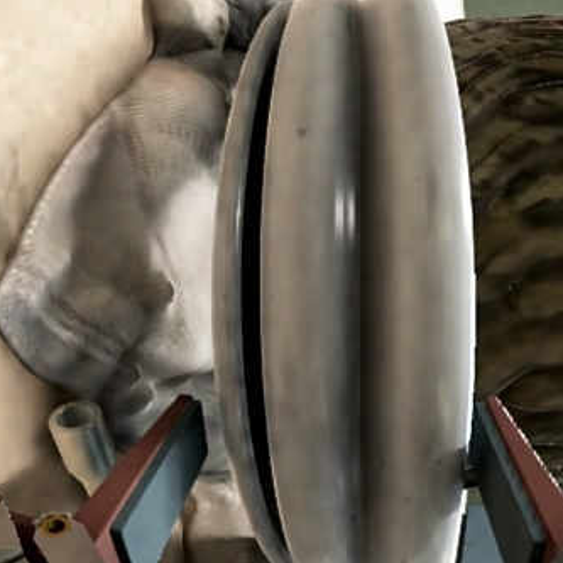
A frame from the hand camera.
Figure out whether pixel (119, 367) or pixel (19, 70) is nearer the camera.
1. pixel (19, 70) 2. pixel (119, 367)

1

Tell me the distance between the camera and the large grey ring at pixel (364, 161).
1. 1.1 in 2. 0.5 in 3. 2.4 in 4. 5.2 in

4

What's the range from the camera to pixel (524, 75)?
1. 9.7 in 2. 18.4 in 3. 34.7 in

2

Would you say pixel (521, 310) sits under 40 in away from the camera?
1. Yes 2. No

1

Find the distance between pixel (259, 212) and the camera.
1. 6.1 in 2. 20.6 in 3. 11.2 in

1

